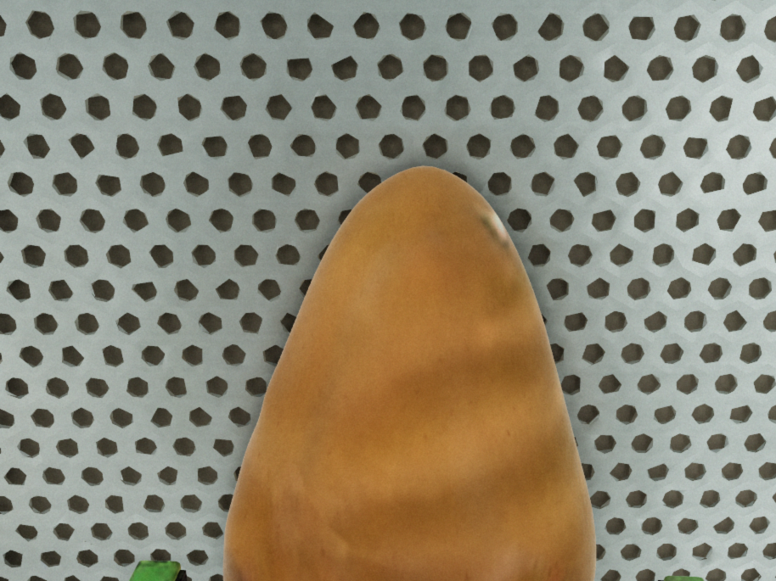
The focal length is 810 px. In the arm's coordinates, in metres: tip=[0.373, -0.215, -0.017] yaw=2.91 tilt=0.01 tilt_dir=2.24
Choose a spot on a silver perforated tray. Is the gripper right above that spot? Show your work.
Silver perforated tray: at (419, 86)
Where the gripper would land: (419, 501)
Offset right in the image ≈ -0.003 m
Offset up in the image ≈ 0.088 m
Image right, in the arm's axes = (cos(yaw), sin(yaw)) = (cos(2.91), sin(2.91)) = (-0.973, 0.230)
Image up, in the arm's axes = (-sin(yaw), cos(yaw)) = (-0.230, -0.973)
Move = offset right × image right + offset up × image up = -0.003 × (-0.973, 0.230) + 0.088 × (-0.230, -0.973) = (-0.017, -0.086) m
New position = tip + move = (0.373, -0.215) + (-0.017, -0.086) = (0.356, -0.301) m
Distance to move = √((-0.017)² + (-0.086)²) = 0.088 m
Lined up (within 0.02 m)? 0.088 ≥ 0.02, so no
